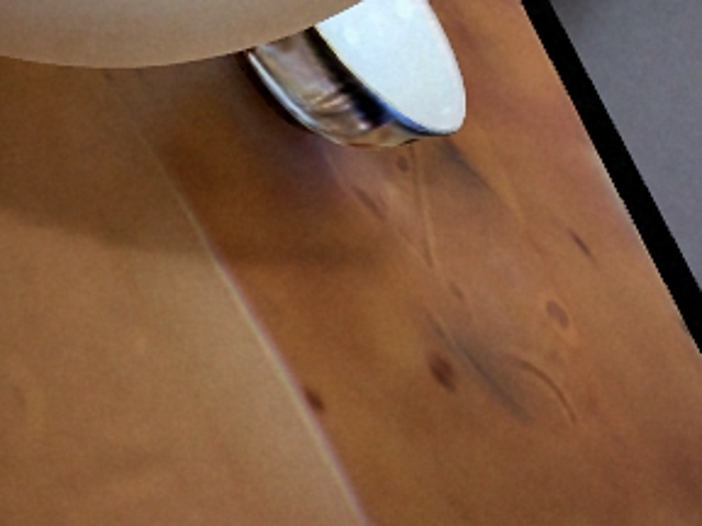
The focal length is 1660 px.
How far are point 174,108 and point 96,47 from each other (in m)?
0.23

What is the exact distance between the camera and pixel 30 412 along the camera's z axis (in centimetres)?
41.2

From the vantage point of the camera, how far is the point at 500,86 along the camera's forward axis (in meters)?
0.81

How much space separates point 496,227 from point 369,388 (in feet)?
0.58

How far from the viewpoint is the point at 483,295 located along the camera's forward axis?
0.66 metres

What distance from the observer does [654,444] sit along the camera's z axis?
28.55 inches

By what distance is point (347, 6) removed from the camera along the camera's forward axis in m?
0.33

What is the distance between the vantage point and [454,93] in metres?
0.63

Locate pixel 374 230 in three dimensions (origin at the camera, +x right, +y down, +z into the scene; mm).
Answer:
(9, -12, 614)

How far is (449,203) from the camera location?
2.237 ft

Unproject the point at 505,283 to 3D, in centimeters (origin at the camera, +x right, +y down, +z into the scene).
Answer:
(6.4, 0.9, 68.6)

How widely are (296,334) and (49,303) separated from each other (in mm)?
110

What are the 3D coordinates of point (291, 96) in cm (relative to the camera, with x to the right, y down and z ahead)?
(-2.1, -5.8, 57.3)

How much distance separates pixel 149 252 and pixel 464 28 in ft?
1.17

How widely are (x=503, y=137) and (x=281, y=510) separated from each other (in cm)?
33.5

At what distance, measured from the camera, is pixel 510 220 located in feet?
2.38

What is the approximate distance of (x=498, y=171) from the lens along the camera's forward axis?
0.74 metres
